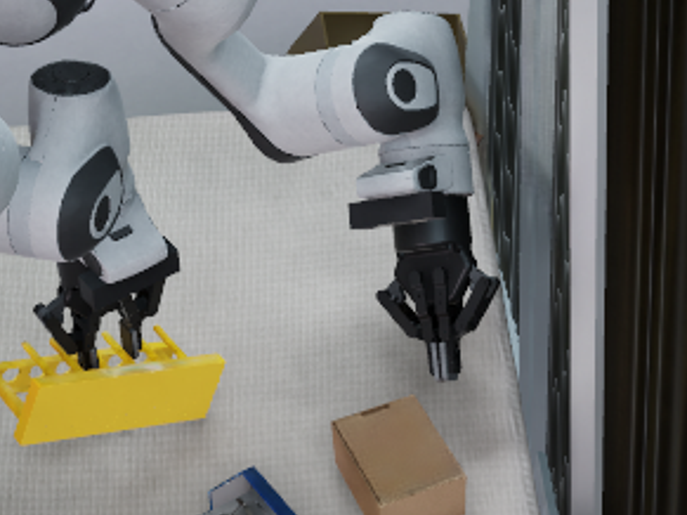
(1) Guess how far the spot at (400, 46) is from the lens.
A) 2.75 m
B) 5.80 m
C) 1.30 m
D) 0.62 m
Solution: A
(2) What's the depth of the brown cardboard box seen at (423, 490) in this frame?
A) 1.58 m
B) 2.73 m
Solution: B
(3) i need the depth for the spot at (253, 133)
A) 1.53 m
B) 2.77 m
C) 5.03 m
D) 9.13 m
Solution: B
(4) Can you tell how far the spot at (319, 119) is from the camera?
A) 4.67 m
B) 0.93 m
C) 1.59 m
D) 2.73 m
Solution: D
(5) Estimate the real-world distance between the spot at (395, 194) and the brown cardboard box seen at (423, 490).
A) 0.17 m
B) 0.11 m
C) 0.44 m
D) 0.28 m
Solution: D
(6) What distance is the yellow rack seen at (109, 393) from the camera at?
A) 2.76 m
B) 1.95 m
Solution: A
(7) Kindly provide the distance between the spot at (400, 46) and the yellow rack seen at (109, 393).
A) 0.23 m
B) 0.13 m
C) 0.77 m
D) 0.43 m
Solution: D
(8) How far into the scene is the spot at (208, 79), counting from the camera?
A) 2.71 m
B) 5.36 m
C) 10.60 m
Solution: A
